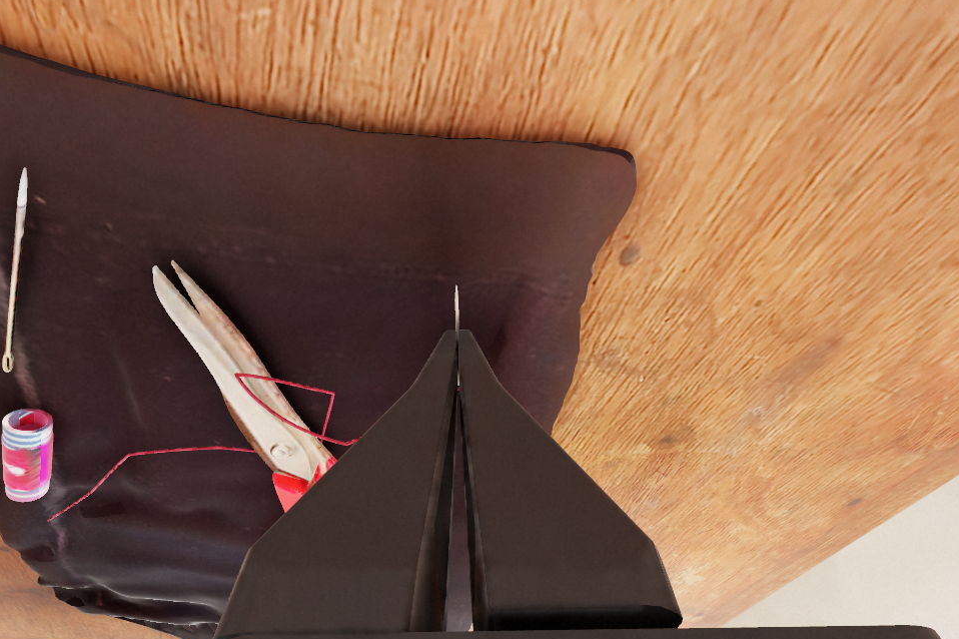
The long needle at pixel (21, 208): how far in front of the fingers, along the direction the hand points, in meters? 0.011 meters.
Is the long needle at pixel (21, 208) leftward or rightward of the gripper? I'd say left.
